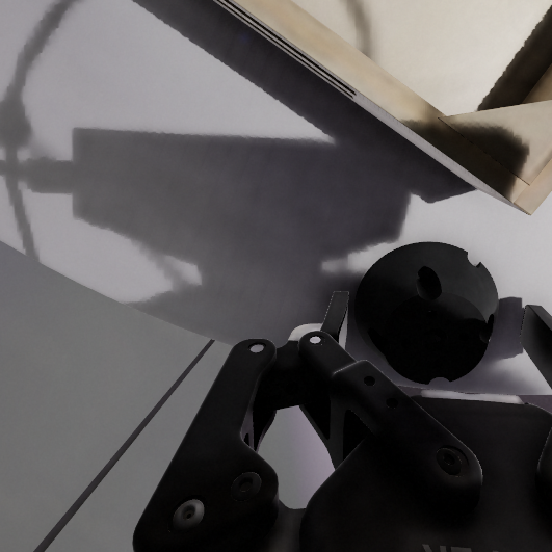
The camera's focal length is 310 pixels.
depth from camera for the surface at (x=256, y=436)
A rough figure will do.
11 centimetres
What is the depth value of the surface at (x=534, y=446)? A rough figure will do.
7 centimetres
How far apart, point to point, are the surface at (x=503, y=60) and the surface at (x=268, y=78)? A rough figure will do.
10 centimetres
